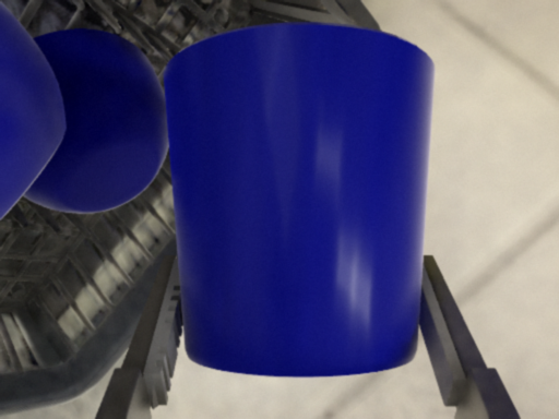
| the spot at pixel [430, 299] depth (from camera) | 0.14 m |
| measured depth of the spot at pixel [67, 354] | 0.37 m |
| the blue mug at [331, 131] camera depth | 0.11 m |
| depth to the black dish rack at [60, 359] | 0.37 m |
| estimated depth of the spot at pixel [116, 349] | 0.35 m |
